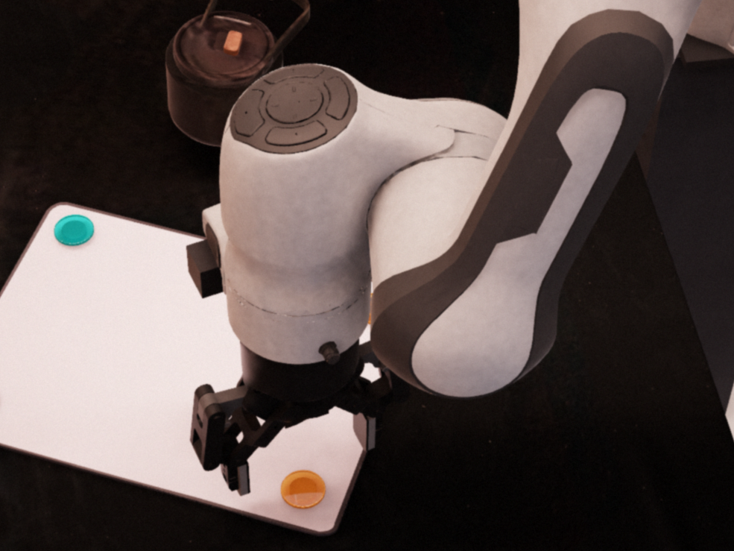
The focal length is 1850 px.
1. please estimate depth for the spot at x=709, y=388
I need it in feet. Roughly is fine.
4
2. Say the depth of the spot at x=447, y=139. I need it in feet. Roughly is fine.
3
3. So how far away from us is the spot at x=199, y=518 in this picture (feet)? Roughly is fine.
4
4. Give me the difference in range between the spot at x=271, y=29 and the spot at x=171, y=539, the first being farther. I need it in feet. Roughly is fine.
1
